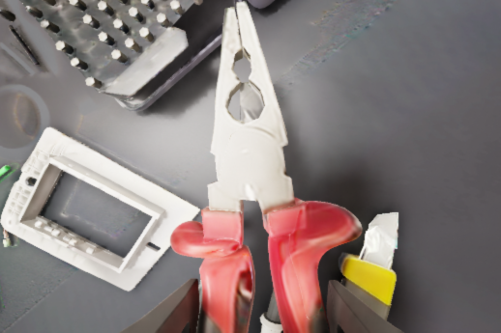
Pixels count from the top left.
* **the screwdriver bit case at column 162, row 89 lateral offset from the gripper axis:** Left by 5.8 cm
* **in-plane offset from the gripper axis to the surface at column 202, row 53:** Left by 3.5 cm; up by 9.0 cm
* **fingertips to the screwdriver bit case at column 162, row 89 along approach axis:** 8.2 cm
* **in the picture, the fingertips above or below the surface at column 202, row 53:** Below
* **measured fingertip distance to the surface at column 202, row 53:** 13.0 cm
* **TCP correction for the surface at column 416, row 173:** Right by 9.4 cm; up by 2.0 cm
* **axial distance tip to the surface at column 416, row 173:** 7.9 cm
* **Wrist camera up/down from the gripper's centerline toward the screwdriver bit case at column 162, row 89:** Up
